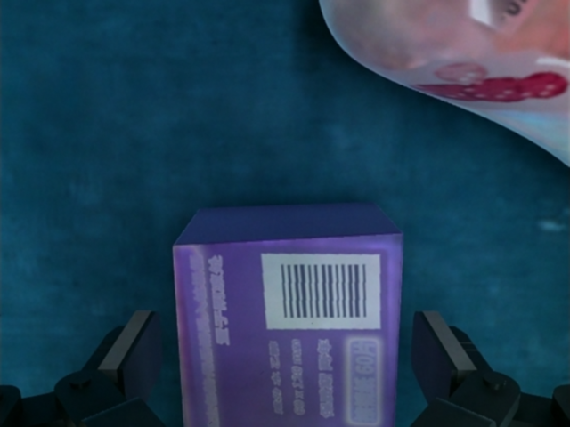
<question>Which way should I jog the tool to line it up with the spot at pixel (237, 200), left or right?</question>
<answer>left</answer>
<question>From the jaws, how far left or right is the spot at pixel (336, 55) (centimetres)? Just the number. Count right as positive.</question>
<answer>+1.7</answer>
<question>In the gripper's frame of reference, is the spot at pixel (237, 200) up or down from the jaws' axis, and how much (centimetres)? Just the number. Count up as positive.</question>
<answer>+4.1</answer>
<question>how much do i slide the jaws over and up or down so they're lined up on the spot at pixel (201, 212)
[centimetres] Just the number. Use signs: + is right and up.</question>
<answer>(-3.0, +3.8)</answer>
